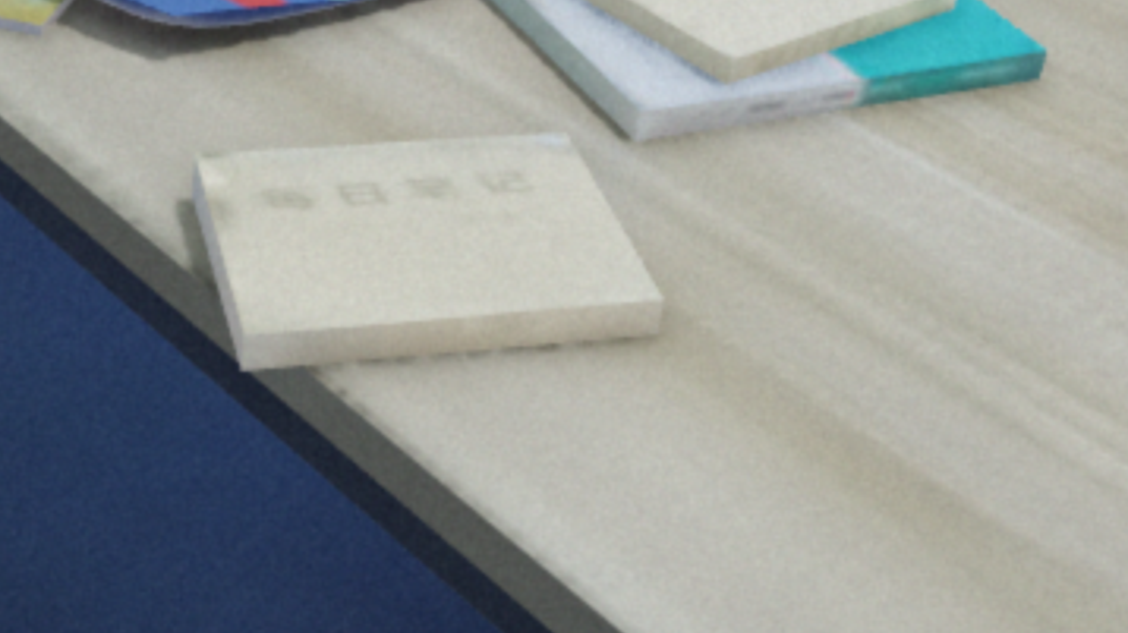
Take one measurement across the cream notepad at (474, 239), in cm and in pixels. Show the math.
Actual size: about 19.2 cm
Opposite edges: (211, 263), (619, 227)
Size in the image = sqrt((619 - 211)^2 + (263 - 227)^2) = 410 px
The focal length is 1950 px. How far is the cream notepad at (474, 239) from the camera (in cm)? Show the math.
Distance from the camera = focal length * actual size / size in the image = 1950 * 19.2 / 410 = 91.3 cm
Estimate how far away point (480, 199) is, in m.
0.913
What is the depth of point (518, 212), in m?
0.906
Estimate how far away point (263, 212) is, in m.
0.887
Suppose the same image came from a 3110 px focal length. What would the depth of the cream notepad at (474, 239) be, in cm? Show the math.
Distance from the camera = focal length * actual size / size in the image = 3110 * 19.2 / 410 = 145.6 cm
